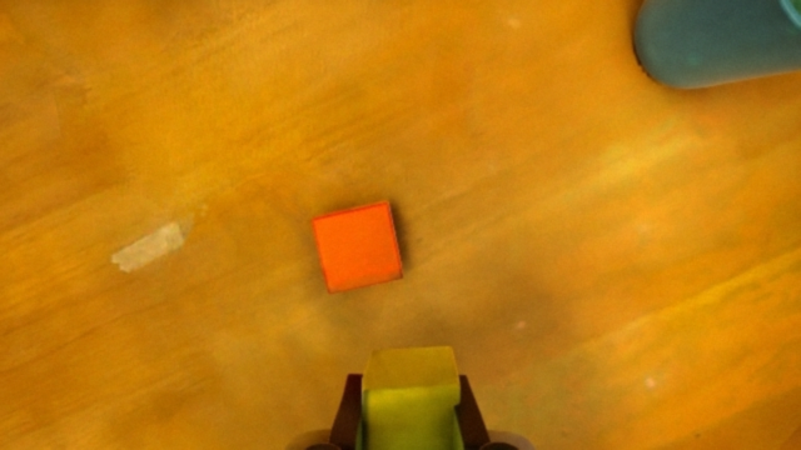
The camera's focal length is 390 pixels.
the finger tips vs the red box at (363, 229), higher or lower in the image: lower
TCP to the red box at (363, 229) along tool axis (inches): 2.1
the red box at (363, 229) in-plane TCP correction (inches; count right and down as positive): [-0.8, -2.1]
